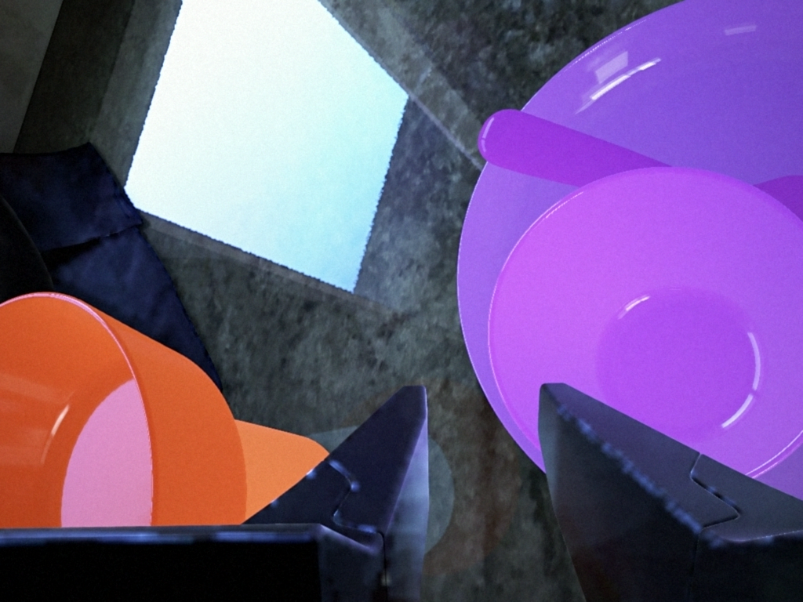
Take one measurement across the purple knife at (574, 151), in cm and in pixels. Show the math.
True size: about 1.9 cm
Edges: (564, 184), (581, 132)
Size in pixels = sqrt((581 - 564)^2 + (184 - 132)^2) = 55 px
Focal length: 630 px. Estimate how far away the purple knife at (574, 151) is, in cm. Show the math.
Distance = focal length * true size / size in pixels = 630 * 1.9 / 55 = 21.8 cm
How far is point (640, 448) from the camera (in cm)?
7.8
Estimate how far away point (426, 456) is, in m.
0.096
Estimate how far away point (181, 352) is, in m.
0.331
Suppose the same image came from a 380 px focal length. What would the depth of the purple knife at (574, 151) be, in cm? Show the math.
Distance = focal length * true size / size in pixels = 380 * 1.9 / 55 = 13.1 cm
